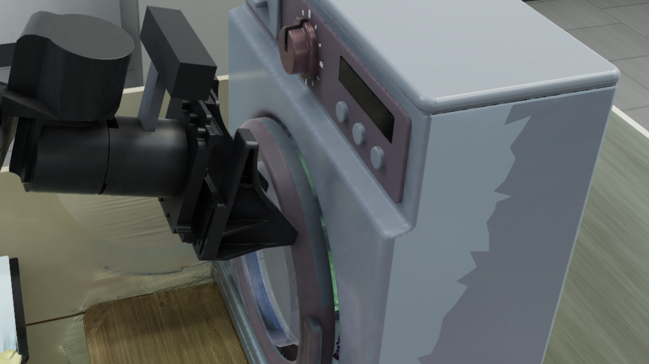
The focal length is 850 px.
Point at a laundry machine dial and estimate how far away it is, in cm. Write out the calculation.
Location: (303, 42)
Endpoints: (295, 19), (301, 76)
Size in the image = √((301 − 295)² + (76 − 19)²) = 57 px
True size ≈ 4.6 cm
Distance = focal length × true size / size in the image = 850 × 4.6 / 57 = 68.6 cm
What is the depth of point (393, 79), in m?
0.54
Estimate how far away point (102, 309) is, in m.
1.03
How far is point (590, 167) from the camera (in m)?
0.58
